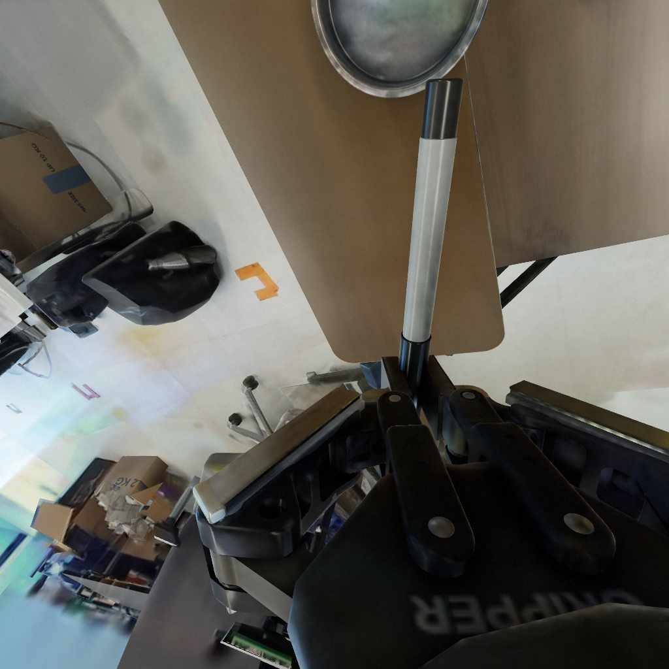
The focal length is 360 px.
[INFO] closer: the marker @ (430, 175) or the surface at (366, 148): the marker @ (430, 175)
[INFO] the surface at (649, 578) distance to camera: 0.064 m
[INFO] which nearer the surface at (544, 364) or the surface at (533, 249): the surface at (533, 249)
[INFO] depth reading for the surface at (647, 602): 0.060 m
